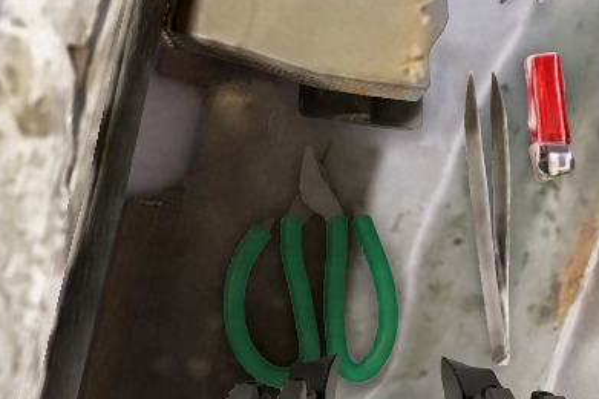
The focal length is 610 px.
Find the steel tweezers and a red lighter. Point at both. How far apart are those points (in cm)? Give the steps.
Steel tweezers: pixel (492, 267), depth ≈ 37.0 cm
Red lighter: pixel (546, 82), depth ≈ 36.5 cm
Gap across the image ≈ 11.5 cm
Depth gap = 37.0 − 36.5 = 0.5 cm
Distance = √(gap across the image² + depth gap²) = √(11.5² + 0.5²) = 11.5 cm
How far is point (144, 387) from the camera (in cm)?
35.0
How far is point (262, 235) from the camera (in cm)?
34.4
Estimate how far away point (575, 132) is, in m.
0.378
